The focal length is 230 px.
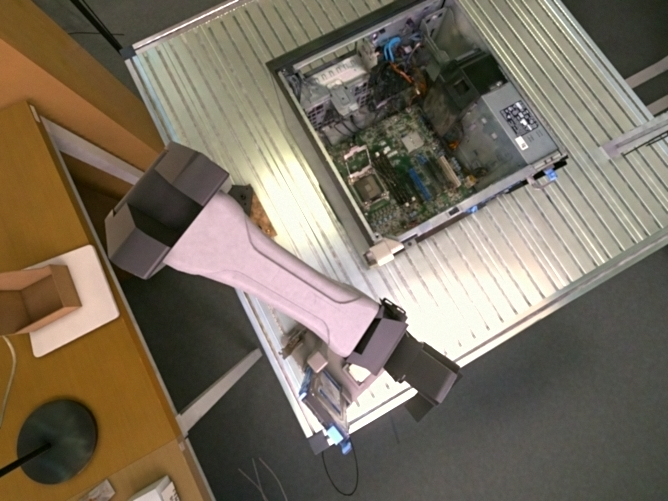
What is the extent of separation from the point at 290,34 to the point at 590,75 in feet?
2.82

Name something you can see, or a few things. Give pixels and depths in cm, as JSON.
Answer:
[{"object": "flat white rectangle", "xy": [76, 326], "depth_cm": 63.4}, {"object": "stand", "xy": [52, 428], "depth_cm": 59.2}, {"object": "hard drive", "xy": [336, 427], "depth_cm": 39.2}, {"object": "open cardboard box", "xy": [36, 297], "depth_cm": 64.4}]

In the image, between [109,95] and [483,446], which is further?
[483,446]

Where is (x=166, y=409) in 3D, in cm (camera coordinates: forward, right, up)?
(62.3, -45.1, -43.0)

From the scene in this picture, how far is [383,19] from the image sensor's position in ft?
1.55

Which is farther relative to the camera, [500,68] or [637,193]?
[637,193]

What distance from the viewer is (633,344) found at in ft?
4.39

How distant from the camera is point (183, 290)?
1.41m

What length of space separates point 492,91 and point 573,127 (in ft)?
1.24

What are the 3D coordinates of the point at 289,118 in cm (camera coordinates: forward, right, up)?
(52.7, -10.2, 30.1)

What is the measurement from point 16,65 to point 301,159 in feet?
3.02

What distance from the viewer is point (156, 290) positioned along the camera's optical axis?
140.7 cm

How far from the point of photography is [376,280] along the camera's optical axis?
0.58 meters

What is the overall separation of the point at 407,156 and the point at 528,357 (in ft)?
4.83

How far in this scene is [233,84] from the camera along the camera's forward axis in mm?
652

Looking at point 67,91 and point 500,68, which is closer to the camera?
point 500,68

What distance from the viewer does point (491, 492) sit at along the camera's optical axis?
1250 mm

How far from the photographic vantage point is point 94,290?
64.7 centimetres
